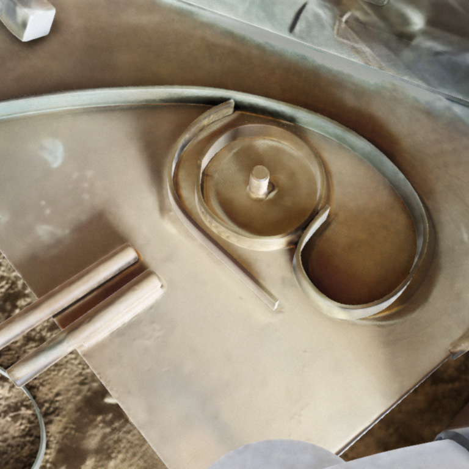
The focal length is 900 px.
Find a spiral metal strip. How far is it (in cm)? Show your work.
Pixel: (233, 134)
Endpoints: (196, 178), (324, 193)
Span in pixels = √((324 - 196)² + (193 - 178)²) = 129 px
True span ≈ 10.0 cm
Distance from the camera = focal length × true span / span in pixels = 900 × 10.0 / 129 = 69.8 cm
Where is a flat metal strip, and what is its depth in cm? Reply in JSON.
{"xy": [43, 436], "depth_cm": 97.1}
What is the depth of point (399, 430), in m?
1.035
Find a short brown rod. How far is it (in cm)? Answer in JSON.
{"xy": [13, 323], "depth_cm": 63.5}
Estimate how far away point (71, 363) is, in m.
1.027
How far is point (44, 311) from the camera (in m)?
0.642
